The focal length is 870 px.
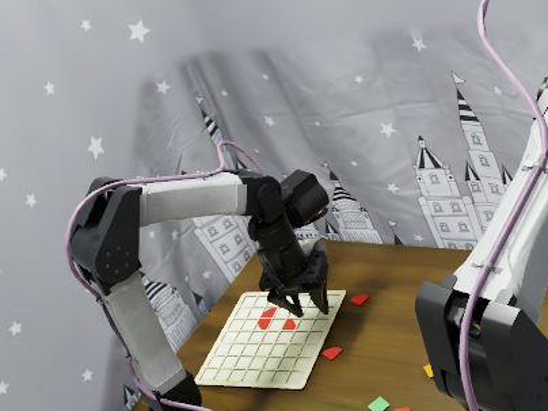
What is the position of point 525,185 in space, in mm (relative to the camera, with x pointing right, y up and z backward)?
(203, 16, -708)

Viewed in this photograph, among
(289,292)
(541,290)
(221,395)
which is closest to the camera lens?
(541,290)

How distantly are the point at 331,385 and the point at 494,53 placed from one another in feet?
2.366

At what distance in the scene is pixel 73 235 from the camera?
1161mm

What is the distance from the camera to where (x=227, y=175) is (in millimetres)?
1249

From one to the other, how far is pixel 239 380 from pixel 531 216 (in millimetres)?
853

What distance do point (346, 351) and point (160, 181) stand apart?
0.448m

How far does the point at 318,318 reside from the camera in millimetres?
1497

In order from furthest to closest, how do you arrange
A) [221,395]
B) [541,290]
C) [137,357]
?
[221,395] > [137,357] > [541,290]

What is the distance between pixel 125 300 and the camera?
3.818 feet

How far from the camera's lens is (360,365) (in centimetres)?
137.6

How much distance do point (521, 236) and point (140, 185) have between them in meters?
0.600

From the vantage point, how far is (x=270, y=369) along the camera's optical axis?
1444 millimetres

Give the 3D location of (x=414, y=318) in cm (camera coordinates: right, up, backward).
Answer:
(22.6, -18.1, -141.1)

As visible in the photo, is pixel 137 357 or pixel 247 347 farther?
pixel 247 347

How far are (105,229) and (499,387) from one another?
1.920 ft

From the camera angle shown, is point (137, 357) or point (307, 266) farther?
point (307, 266)

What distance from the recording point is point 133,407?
151.9cm

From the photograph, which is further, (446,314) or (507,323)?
(446,314)

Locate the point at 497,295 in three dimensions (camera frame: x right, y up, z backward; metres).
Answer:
(0.171, -0.069, -0.673)

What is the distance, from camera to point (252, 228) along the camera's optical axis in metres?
1.295

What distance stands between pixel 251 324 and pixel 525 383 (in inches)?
36.22

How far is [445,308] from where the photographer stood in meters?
0.693
